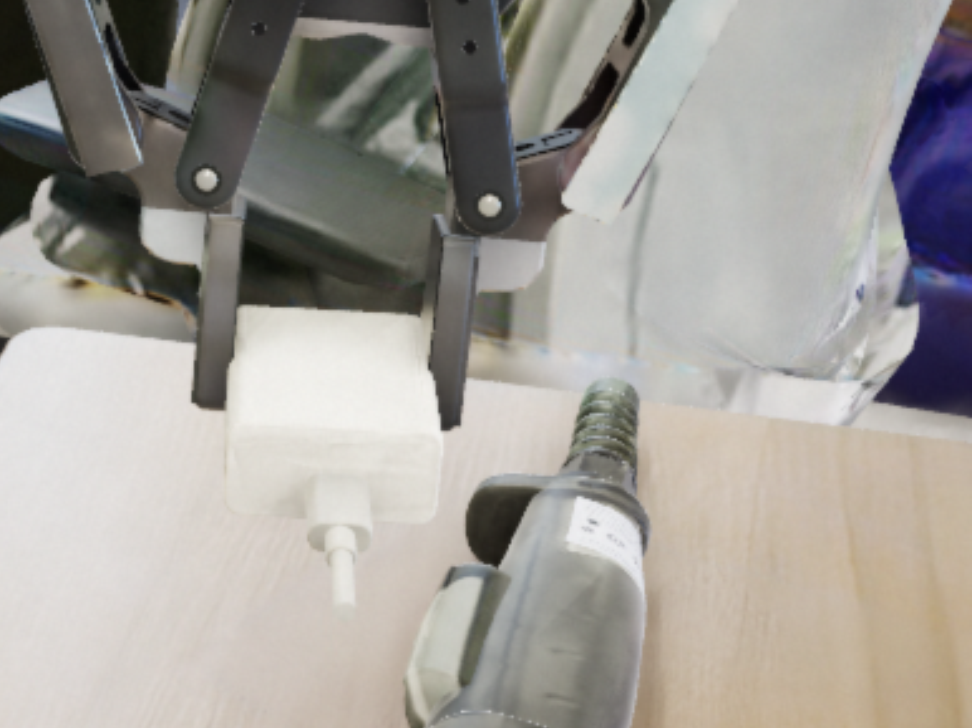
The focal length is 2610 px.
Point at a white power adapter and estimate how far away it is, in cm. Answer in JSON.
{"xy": [343, 404], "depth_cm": 46.9}
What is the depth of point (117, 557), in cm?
77.8
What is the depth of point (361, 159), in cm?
134.2
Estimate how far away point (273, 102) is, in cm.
139.8
